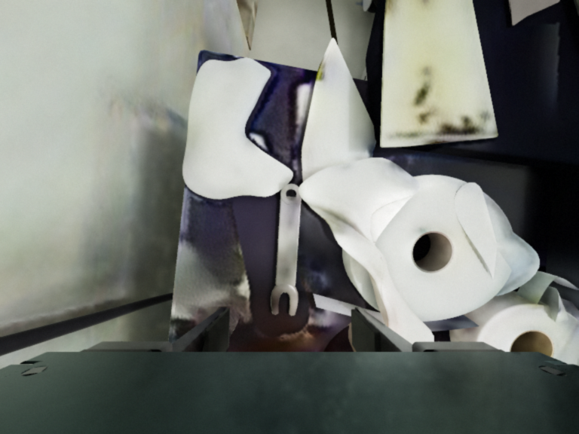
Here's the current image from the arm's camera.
what is distance of the white sheet located at (342, 115) to the camera
1) 19.8 cm
2) 4.4 cm
3) 2.1 cm
4) 9.3 cm
1) 19.8 cm
What's the z-distance of the steel spanner located at (289, 245) from the camera?
1) 12.4 cm
2) 34.8 cm
3) 20.8 cm
3) 20.8 cm
What is the Euclidean distance between the white rag located at (209, 154) and the white sheet located at (342, 115)?
1) 6.4 cm
2) 12.4 cm
2) 12.4 cm
Tell me the distance from the viewpoint to the cream strip located at (431, 46).
1) 7.8 cm
2) 36.9 cm
3) 16.9 cm
3) 16.9 cm
The white rag located at (209, 154) — depth?
1) 40.1 cm
2) 19.2 cm
2) 19.2 cm
How far away from the viewer does the spot at pixel (217, 339) sit?
1) 57.2 cm
2) 12.0 cm
3) 26.2 cm
4) 5.5 cm
2) 12.0 cm
